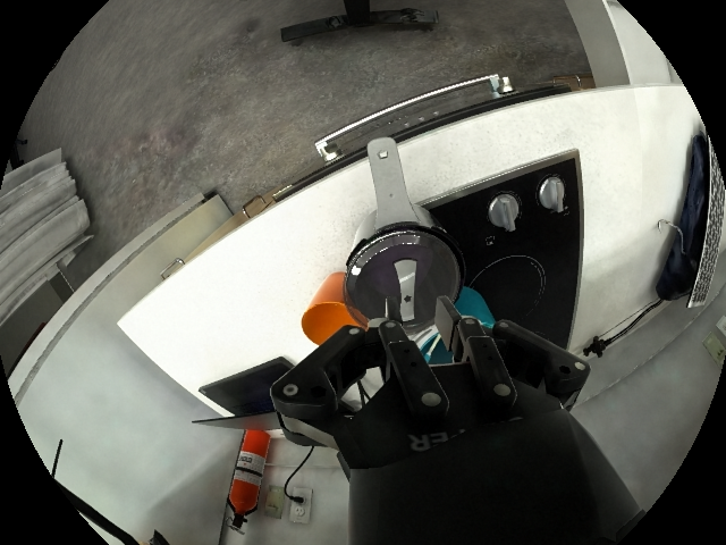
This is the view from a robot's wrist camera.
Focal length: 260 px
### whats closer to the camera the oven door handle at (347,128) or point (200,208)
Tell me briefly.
the oven door handle at (347,128)

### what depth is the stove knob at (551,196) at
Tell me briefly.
Depth: 24.6 cm.

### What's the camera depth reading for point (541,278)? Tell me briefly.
Point (541,278) sits about 32.3 cm away.

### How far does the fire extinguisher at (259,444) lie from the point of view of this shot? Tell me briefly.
Around 63.9 cm.

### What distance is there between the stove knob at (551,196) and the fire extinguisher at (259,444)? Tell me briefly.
Straight line: 93.6 cm.

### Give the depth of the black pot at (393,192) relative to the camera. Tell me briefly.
About 19.6 cm from the camera.

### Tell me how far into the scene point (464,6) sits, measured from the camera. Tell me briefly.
It's 61.0 cm away.

